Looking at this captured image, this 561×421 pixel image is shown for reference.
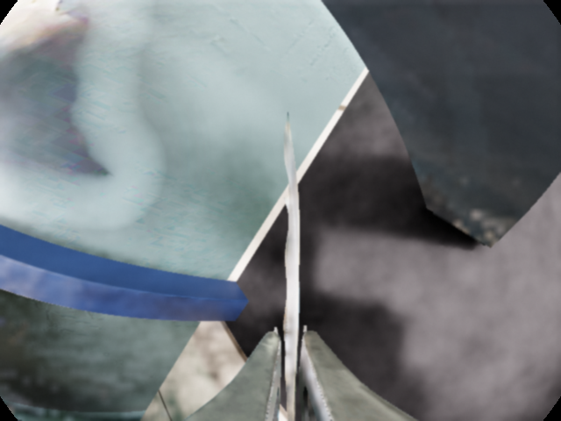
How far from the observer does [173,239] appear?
0.199 meters

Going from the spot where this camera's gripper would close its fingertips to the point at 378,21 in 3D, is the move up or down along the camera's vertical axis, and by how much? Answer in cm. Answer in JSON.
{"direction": "up", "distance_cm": 8.0}

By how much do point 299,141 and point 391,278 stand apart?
0.154 meters

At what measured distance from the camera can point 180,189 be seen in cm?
18.0

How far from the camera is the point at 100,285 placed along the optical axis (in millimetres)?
124

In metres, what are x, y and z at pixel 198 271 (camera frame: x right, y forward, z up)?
(-0.089, 0.234, -0.066)

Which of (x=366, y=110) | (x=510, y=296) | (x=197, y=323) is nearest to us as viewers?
(x=510, y=296)

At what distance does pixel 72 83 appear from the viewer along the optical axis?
9.1cm

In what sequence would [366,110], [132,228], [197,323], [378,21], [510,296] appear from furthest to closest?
[197,323], [366,110], [132,228], [510,296], [378,21]

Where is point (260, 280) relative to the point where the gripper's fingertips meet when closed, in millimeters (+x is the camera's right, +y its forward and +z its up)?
(-23, 159, -26)

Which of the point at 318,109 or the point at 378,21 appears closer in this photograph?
the point at 378,21

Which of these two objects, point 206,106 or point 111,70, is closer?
point 111,70

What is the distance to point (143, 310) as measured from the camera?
156mm

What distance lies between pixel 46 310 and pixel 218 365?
21.2cm

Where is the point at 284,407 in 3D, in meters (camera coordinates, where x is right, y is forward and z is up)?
(0.004, 0.162, -0.184)

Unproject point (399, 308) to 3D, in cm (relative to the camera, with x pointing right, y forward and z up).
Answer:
(8.3, 13.8, -6.9)

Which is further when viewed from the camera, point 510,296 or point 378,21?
point 510,296

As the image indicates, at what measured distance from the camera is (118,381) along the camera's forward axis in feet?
0.791

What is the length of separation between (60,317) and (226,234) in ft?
0.719

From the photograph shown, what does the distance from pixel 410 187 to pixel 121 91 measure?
22.1 centimetres

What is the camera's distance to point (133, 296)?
5.70 inches

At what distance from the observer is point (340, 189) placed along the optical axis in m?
0.200

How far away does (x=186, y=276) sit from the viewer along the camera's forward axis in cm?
20.4

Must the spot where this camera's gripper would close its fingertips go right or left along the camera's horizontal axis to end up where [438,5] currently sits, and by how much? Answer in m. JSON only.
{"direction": "right", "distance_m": 0.020}

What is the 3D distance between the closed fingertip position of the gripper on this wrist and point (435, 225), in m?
0.131

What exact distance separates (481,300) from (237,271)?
238 millimetres
